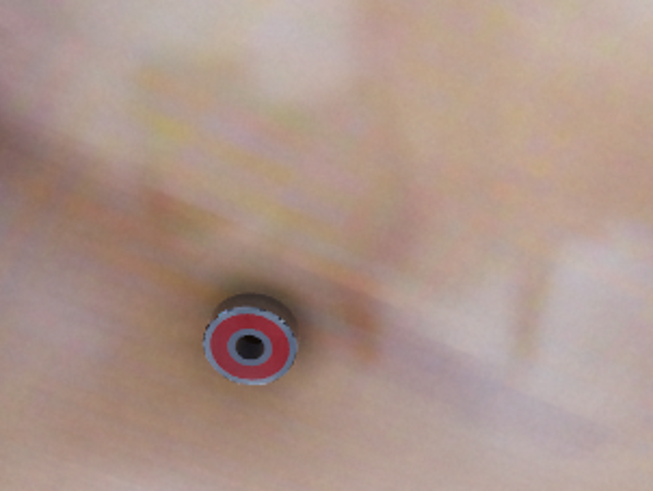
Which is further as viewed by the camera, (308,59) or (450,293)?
(450,293)

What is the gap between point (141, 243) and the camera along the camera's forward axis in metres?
0.224

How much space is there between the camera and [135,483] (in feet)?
0.832

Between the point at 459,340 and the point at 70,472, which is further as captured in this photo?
the point at 70,472

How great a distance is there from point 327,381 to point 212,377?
2.4 centimetres

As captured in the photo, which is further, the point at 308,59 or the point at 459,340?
the point at 459,340

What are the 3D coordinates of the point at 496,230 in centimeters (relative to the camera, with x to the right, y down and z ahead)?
(3.4, -0.3, 21.6)

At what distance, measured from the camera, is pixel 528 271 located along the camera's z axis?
0.720 feet

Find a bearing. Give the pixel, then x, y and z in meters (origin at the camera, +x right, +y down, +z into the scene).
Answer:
[251,312], at (-0.015, 0.013, 0.222)

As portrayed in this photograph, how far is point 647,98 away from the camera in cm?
20.0

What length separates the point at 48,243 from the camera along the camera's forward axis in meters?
0.226

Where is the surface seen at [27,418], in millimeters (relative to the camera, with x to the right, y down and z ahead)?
(-64, 38, 247)

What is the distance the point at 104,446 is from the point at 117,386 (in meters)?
0.017

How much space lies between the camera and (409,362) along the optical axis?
9.14 inches

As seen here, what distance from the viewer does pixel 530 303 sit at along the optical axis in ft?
0.732

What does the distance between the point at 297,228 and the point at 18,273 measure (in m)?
0.057

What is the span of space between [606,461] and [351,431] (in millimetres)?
58

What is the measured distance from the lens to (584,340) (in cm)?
22.6
